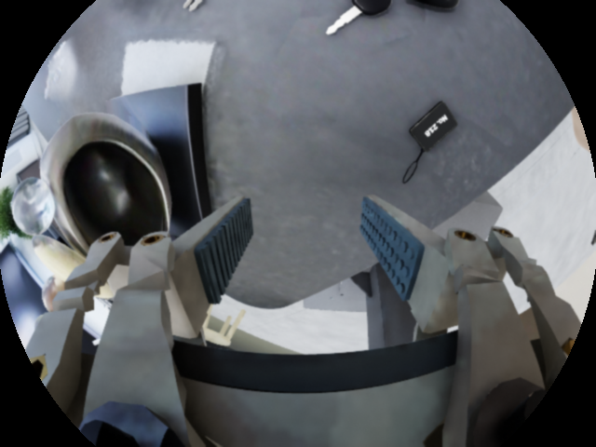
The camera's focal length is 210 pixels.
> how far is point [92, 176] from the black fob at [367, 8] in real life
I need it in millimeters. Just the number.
286
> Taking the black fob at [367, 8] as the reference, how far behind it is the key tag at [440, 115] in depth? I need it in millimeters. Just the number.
46
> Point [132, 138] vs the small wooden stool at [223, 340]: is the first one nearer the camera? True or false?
true
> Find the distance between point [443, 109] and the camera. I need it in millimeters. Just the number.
130
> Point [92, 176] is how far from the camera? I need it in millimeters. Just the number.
132
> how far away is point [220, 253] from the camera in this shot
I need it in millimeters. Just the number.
59
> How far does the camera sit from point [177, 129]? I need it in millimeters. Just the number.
156
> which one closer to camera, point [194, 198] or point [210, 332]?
point [194, 198]
